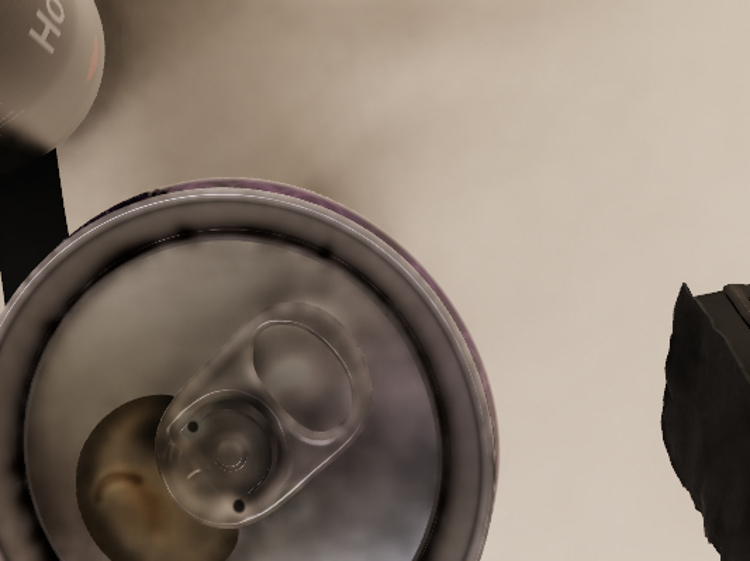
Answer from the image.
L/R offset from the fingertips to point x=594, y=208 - 3 inches right
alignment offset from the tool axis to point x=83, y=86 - 2 inches left / 0 inches up
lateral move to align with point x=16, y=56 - 2 inches left
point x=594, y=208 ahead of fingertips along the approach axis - 5 inches
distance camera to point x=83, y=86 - 9 inches
